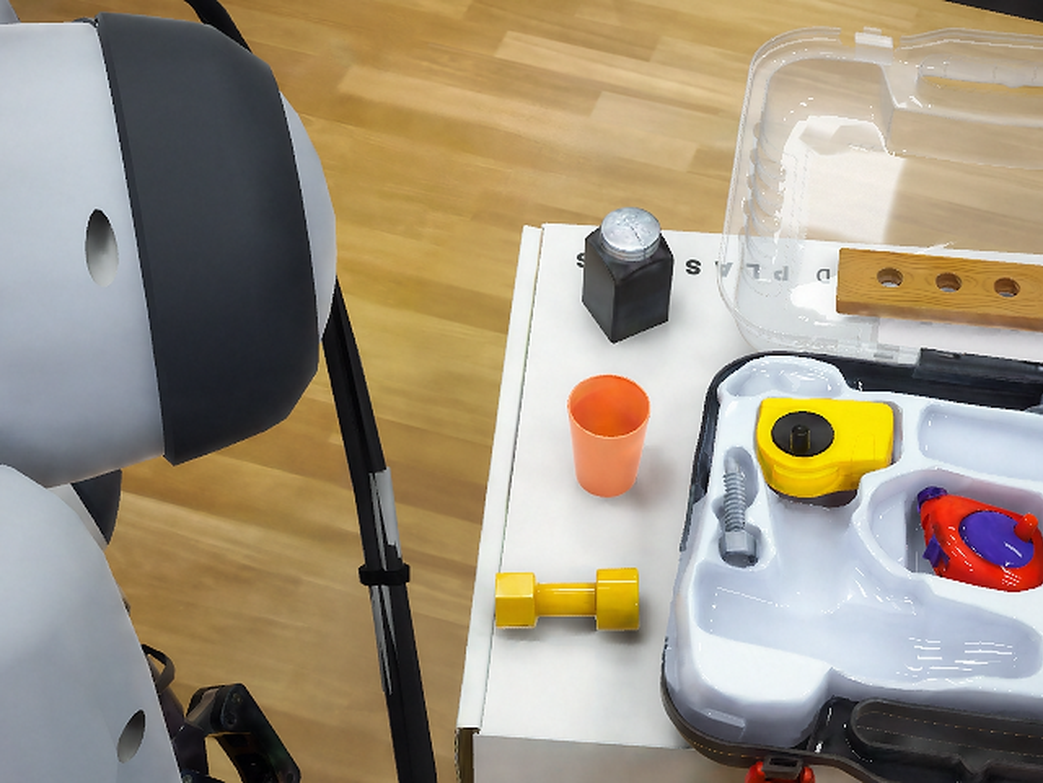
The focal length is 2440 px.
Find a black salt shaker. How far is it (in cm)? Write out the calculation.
Pixel: (618, 278)
Edges: (583, 273), (672, 277)
Apparent span = sqrt((672 - 583)^2 + (277 - 273)^2) = 89 px
Actual span: about 4.7 cm
Depth = focal length * actual span / apparent span = 2440 * 4.7 / 89 = 128.9 cm
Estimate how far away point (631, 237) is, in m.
1.219
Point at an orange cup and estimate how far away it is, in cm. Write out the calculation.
Pixel: (608, 447)
Edges: (608, 373), (608, 497)
Apparent span = 497 - 373 = 124 px
Actual span: about 6.2 cm
Depth = focal length * actual span / apparent span = 2440 * 6.2 / 124 = 122.0 cm
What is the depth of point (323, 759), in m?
1.229
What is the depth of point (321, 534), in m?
1.320
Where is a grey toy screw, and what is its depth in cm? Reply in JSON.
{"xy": [730, 540], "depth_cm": 111.5}
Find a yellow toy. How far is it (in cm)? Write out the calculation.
Pixel: (833, 455)
Edges: (756, 447), (892, 447)
Apparent span = 892 - 756 = 136 px
Actual span: about 6.5 cm
Depth = focal length * actual span / apparent span = 2440 * 6.5 / 136 = 116.6 cm
